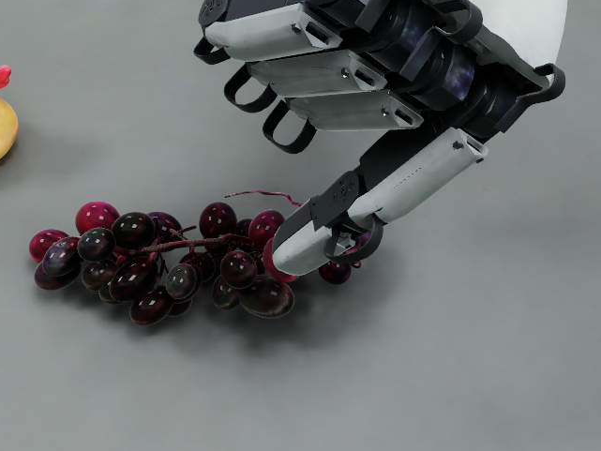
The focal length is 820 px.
Measured from the camera, the farther of the spot at (x=51, y=160) and the spot at (x=208, y=368) is the spot at (x=51, y=160).
In camera coordinates, the spot at (x=314, y=407) has a depth of 37.2 cm.
The distance from the camera to the spot at (x=497, y=344) is 39.0 cm.
